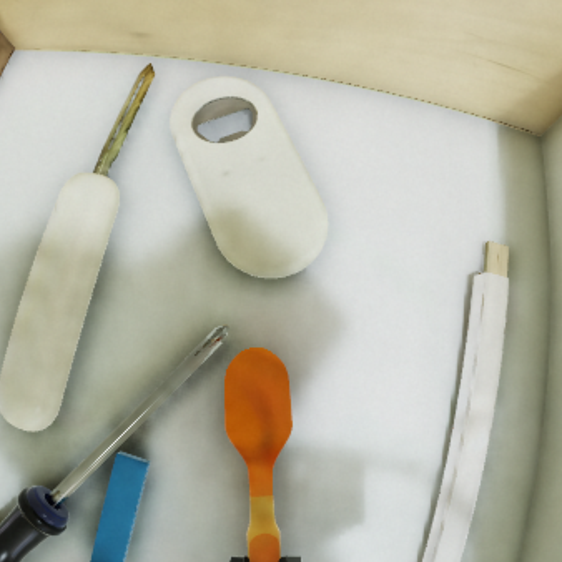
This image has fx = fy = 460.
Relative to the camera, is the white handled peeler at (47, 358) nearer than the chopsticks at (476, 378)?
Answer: yes
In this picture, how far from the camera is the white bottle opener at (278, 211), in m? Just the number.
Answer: 0.189
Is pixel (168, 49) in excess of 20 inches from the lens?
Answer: no
